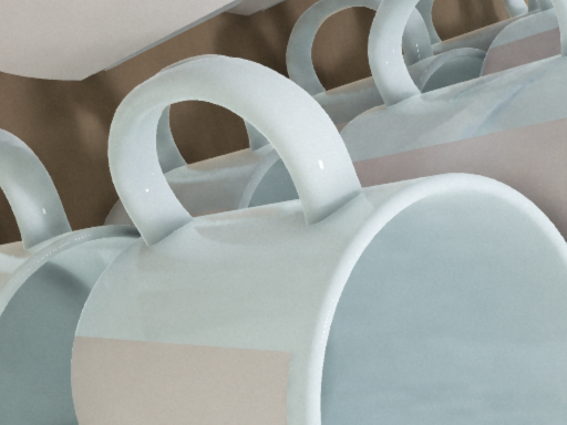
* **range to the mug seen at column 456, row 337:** 21 centimeters.
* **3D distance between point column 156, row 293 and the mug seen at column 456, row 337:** 8 centimeters.
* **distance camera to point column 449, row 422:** 21 centimeters.
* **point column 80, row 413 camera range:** 20 centimeters.
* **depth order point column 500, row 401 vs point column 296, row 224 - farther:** Point column 500, row 401.
